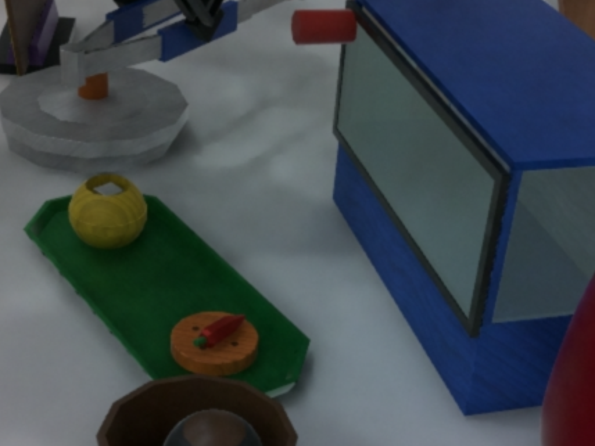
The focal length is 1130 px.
Query: From the yellow rounded toy food at <104, 213>, how far is point <279, 35>, in centimeters? Reply in plain English.
Result: About 31.6 cm, straight-line.
Query: In terms of depth, which comes first from the camera: point <82, 385> or point <529, 2>? Reply in plain English.
Result: That would be point <82, 385>.
Query: Out of point <279, 35> and point <7, 243>, which one is the farther away? Reply in plain English.
Result: Point <279, 35> is the farther one.
